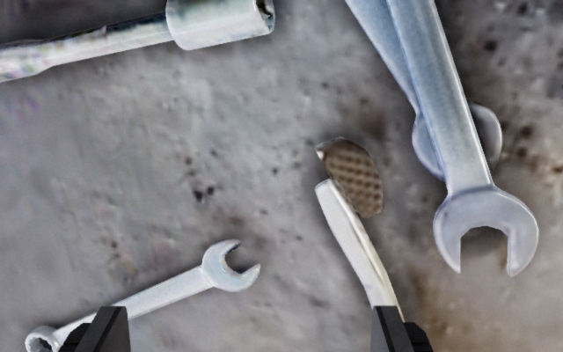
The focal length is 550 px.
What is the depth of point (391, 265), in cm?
24.6
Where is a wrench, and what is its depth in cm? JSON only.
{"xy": [215, 273], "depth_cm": 26.3}
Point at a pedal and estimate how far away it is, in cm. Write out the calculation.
Pixel: (355, 178)
Endpoints: (340, 136), (365, 291)
Span in the image = sqrt((365 - 340)^2 + (291 - 136)^2) = 157 px
Actual span: about 7.1 cm
Distance from the camera = focal length * actual span / span in the image = 550 * 7.1 / 157 = 24.9 cm
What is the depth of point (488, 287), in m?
0.239
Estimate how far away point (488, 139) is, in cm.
21.0
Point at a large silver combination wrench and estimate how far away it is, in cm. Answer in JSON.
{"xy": [445, 92], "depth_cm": 20.2}
